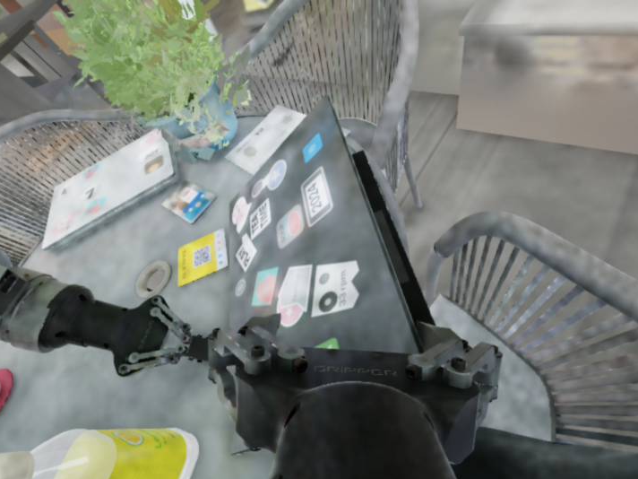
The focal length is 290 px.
Input: Give the distance from the end effector fingertips to the blue card near (x=198, y=199).
A. 901 mm
B. 445 mm
Output: B
Input: How far should I advance the hand so its fingertips are level with the yellow card near (x=204, y=257)?
A. 1719 mm
B. 242 mm
C. 466 mm
D. 895 mm
Output: B
Input: Move the jaws to point at the yellow card near (x=204, y=257): how far each way?
A. 227 mm to the left, then 16 mm up
B. 227 mm to the right, then 16 mm up
Output: A
Input: As seen by the hand camera, should the hand move up or down to line up on the spot at (x=259, y=263)?
A. up
B. down
Output: A
Input: How far is the spot at (x=259, y=263) beyond where the jaws currently end, along the gripper axis?
A. 137 mm
B. 634 mm
C. 295 mm
Output: A
Input: How much farther forward along the tool axis is the spot at (x=251, y=478) than the fingertips?
A. 85 mm
B. 51 mm
C. 141 mm
D. 234 mm
Output: B
